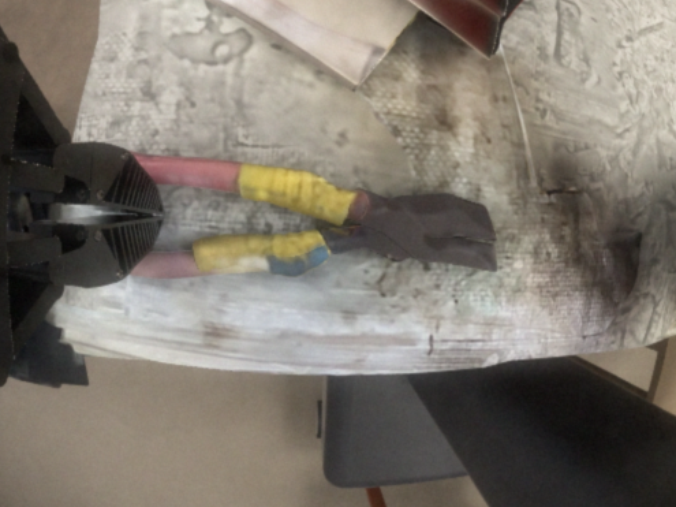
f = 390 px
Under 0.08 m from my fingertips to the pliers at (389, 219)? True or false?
false
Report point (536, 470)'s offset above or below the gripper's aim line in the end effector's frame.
down: 0.215 m
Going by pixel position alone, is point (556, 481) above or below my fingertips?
below
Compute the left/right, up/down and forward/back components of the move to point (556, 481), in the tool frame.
right: 0.274 m; down: 0.208 m; forward: 0.057 m
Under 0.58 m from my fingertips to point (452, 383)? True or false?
true
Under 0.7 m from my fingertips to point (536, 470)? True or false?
true
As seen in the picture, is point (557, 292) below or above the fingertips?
below
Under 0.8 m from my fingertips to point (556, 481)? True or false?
true
